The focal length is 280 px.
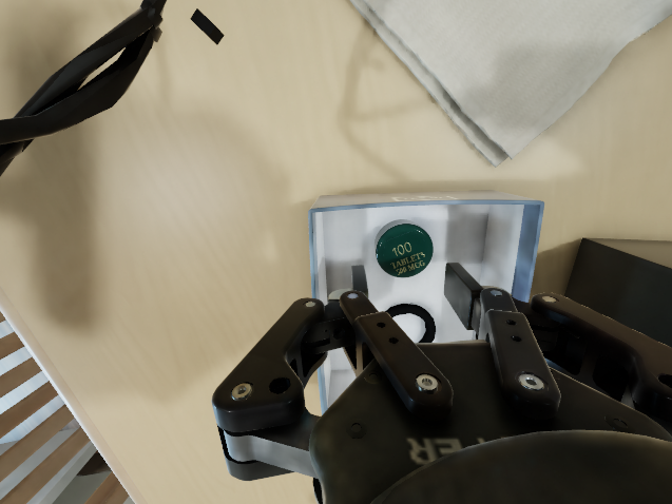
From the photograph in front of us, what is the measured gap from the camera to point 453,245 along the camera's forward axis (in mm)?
209

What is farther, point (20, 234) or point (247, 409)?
point (20, 234)

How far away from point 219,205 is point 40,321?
19.5 cm

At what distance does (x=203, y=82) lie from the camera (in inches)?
7.19

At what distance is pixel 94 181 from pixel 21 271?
106mm

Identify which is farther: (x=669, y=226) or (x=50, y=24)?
(x=669, y=226)

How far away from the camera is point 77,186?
208 millimetres

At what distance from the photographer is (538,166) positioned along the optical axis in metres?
0.19

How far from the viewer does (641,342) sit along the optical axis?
86 millimetres

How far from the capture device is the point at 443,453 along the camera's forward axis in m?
0.06

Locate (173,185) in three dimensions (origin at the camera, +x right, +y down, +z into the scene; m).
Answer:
(-0.116, -0.048, 0.205)

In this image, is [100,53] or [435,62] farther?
[435,62]

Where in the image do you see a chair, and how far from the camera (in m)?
[16, 503], 0.372 m

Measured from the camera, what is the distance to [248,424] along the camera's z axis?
7.3cm

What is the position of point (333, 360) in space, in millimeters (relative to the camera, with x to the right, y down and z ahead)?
(-1, 94, 247)

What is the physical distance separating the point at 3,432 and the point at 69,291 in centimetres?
32.1

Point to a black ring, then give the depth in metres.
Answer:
(398,310), 0.220 metres

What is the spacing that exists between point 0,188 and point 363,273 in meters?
0.27

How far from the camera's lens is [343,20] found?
169 mm
